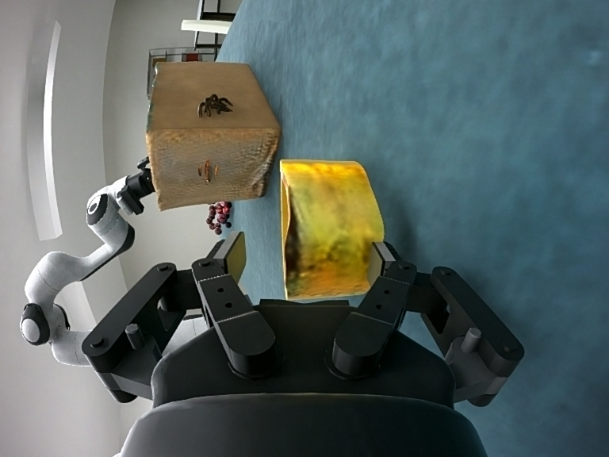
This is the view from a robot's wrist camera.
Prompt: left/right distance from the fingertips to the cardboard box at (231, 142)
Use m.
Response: Left 0.083 metres

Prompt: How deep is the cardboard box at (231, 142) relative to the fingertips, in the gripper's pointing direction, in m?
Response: 0.160 metres

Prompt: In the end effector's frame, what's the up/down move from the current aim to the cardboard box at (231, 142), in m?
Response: Up 0.055 metres

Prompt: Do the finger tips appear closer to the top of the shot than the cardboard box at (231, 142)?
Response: No

